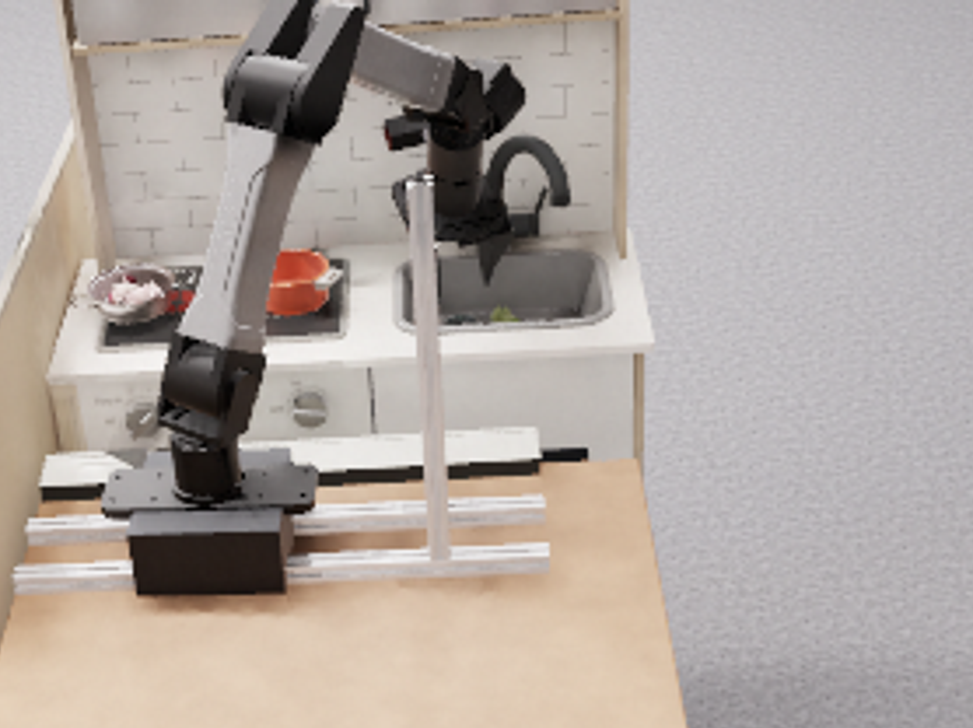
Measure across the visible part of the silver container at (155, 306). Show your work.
Physical size ~ 9.7 cm
Opposite edges: (87, 292), (175, 292)
Size in pixels = 175 - 87 = 88 px
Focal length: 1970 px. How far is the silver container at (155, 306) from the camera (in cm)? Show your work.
Depth = focal length * physical size / size in pixels = 1970 * 9.7 / 88 = 217.1 cm
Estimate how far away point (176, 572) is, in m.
1.813
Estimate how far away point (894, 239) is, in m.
3.519
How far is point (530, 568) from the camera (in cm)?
180.8
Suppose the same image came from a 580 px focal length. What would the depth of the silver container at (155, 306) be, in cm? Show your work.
Depth = focal length * physical size / size in pixels = 580 * 9.7 / 88 = 63.9 cm
